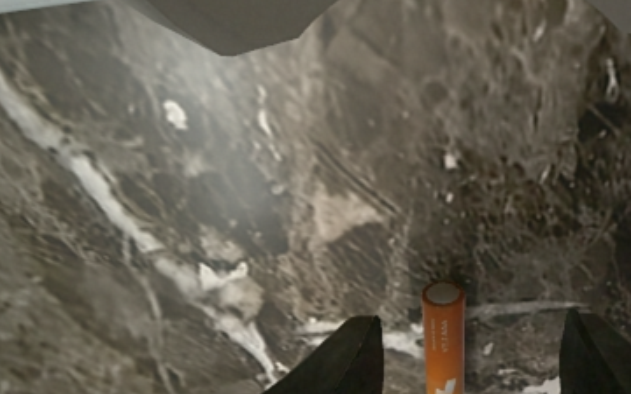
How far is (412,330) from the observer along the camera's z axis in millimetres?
132

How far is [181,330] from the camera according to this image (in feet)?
0.47

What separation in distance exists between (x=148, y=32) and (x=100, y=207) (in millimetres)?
41

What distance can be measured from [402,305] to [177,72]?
0.07 metres

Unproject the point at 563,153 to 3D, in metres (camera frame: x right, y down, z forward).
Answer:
(0.050, -0.009, 0.101)

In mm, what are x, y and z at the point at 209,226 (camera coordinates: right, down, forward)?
(-21, 8, 126)

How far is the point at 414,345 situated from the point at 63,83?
0.301 feet

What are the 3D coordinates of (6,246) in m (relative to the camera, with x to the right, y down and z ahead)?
(-0.065, 0.013, 0.139)

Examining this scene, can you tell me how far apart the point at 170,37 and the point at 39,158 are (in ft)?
0.13

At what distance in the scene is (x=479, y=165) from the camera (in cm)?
10.6

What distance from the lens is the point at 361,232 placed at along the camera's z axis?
12.0 centimetres

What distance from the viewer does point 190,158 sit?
11.9 centimetres

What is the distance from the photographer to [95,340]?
151 millimetres

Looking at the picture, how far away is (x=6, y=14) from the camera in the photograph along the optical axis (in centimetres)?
11.1

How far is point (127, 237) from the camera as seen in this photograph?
0.13m

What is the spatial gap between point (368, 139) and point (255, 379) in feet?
0.26

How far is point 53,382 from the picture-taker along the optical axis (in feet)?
0.54
